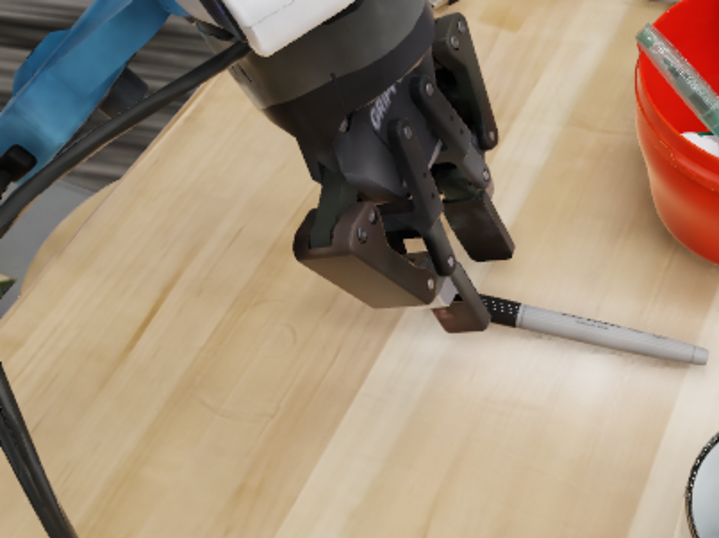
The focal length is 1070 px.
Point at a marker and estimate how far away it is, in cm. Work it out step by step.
Position in the image: (589, 326)
Endpoints: (517, 315), (708, 357)
Apparent size = sqrt((708 - 517)^2 + (357 - 315)^2) = 196 px
Actual size ≈ 8.6 cm
Distance = focal length * actual size / apparent size = 1070 * 8.6 / 196 = 46.9 cm
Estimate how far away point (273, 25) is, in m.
0.286
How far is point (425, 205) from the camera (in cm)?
40.5
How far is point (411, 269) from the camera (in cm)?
39.9
